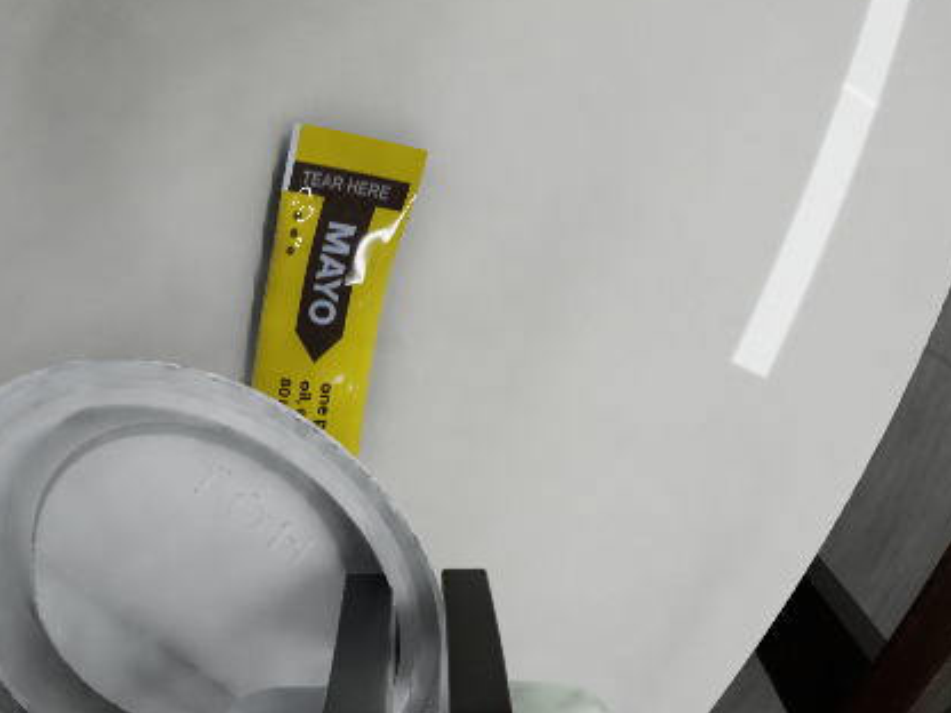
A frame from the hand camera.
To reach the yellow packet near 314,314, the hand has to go left.
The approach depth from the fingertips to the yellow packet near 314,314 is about 5.9 cm.
